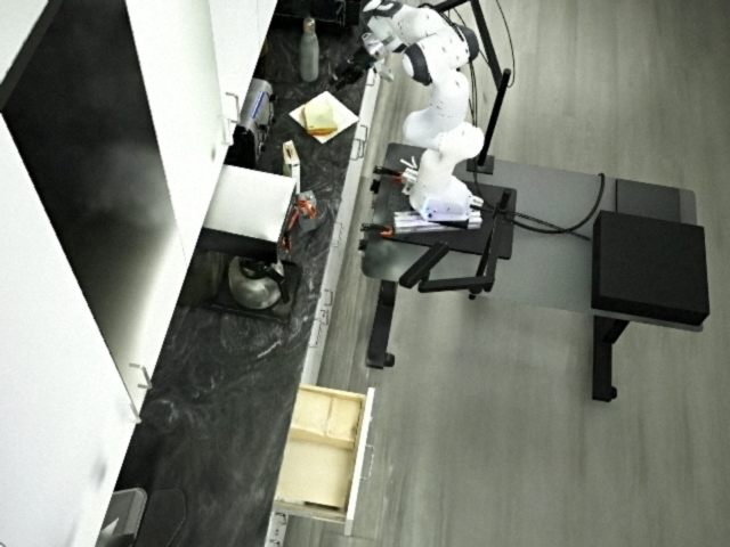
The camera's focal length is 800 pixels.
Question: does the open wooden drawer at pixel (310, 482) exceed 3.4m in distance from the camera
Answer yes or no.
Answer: no

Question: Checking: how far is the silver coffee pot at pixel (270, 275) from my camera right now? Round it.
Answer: roughly 2.3m

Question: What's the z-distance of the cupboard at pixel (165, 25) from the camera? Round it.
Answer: roughly 1.5m

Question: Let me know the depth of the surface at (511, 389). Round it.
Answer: roughly 3.3m

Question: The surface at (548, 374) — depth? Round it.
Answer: roughly 3.4m

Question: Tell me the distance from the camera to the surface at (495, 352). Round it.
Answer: roughly 3.4m

